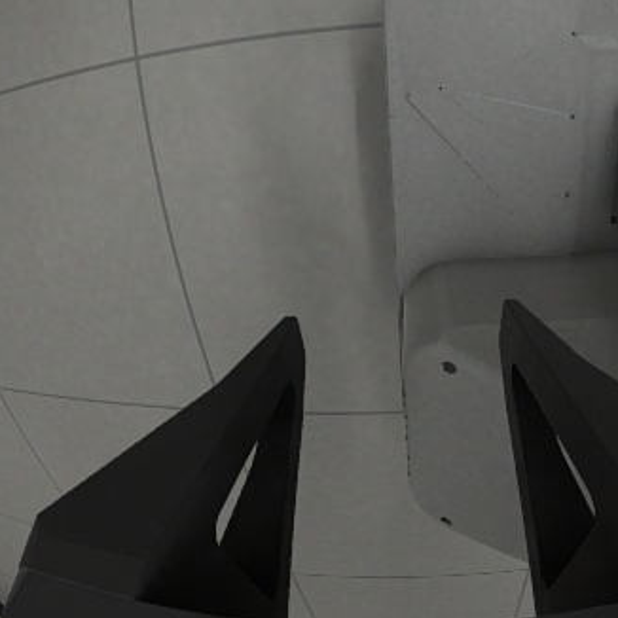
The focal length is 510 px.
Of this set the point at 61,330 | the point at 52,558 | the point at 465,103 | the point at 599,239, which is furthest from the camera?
the point at 61,330

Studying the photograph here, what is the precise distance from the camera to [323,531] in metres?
1.071

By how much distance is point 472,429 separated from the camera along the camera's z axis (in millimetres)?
334

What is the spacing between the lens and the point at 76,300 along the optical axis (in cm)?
83.8

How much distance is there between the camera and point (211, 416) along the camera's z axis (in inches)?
3.09

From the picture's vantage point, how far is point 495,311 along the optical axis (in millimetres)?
334

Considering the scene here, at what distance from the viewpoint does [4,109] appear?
673 mm

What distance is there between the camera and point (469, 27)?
0.309m

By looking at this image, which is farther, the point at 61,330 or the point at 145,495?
the point at 61,330

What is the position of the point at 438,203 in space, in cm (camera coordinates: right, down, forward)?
(10.3, -8.4, 38.7)

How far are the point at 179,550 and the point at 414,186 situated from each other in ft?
1.194

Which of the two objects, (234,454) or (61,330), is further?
(61,330)

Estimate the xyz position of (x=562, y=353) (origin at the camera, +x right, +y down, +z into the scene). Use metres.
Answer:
(0.042, 0.009, 0.078)

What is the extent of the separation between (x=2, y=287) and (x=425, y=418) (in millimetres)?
854

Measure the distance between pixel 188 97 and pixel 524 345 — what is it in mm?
630

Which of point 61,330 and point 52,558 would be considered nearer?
point 52,558

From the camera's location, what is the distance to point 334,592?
4.077ft

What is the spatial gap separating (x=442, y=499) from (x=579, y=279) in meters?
0.216

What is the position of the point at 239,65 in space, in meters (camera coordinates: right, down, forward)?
(-0.097, -0.299, 0.581)

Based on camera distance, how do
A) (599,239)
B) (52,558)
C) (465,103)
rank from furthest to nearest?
1. (599,239)
2. (465,103)
3. (52,558)

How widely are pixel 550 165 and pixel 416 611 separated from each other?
1345 mm

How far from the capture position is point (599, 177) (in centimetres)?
34.9

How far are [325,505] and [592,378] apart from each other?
3.360 feet
